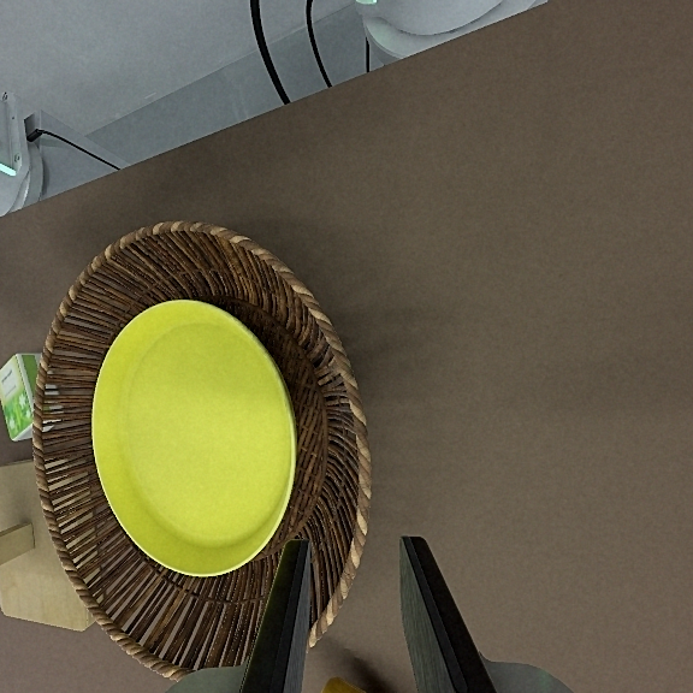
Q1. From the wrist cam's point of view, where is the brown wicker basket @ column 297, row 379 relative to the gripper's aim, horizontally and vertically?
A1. Correction is 0.032 m to the left and 0.041 m up.

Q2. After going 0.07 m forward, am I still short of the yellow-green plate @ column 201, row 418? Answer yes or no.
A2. yes

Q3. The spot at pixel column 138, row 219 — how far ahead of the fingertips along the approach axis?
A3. The spot at pixel column 138, row 219: 0.171 m.

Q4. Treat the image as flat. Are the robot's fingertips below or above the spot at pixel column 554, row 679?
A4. The robot's fingertips appear above the spot at pixel column 554, row 679 in the image.

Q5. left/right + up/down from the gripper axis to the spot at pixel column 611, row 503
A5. The sideways and vertical offset from the gripper's axis to the spot at pixel column 611, row 503 is 0.126 m to the right and 0.014 m down.

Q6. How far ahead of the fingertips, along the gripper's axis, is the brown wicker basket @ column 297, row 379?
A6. Still 0.109 m.

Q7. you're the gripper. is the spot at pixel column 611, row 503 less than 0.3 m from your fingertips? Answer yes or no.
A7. yes

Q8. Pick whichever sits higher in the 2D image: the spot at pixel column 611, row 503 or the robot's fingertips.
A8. The spot at pixel column 611, row 503 is higher in the 2D image.

